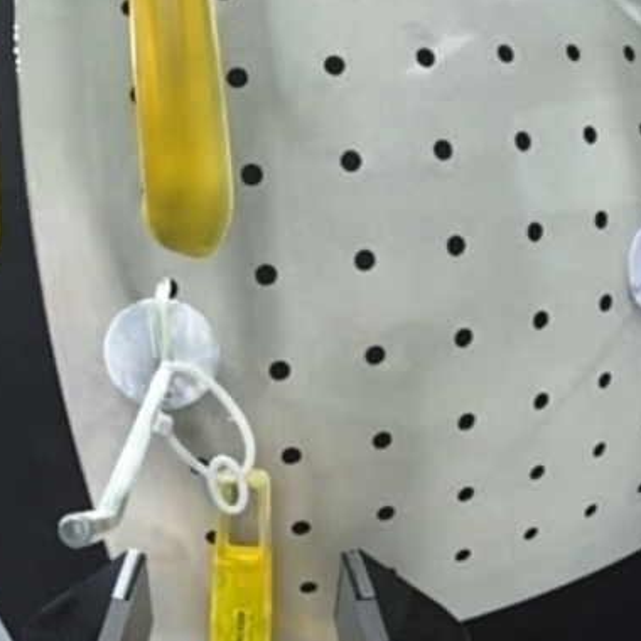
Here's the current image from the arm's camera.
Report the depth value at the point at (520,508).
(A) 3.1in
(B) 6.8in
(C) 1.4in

(B) 6.8in

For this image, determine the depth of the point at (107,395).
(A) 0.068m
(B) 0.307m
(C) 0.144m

(C) 0.144m

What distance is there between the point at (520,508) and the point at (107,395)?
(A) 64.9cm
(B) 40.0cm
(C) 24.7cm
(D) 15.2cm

(D) 15.2cm

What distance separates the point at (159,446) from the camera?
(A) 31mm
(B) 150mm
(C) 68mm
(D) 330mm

(B) 150mm

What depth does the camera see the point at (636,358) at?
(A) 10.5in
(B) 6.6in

(B) 6.6in

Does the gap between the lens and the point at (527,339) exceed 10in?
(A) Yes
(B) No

(B) No

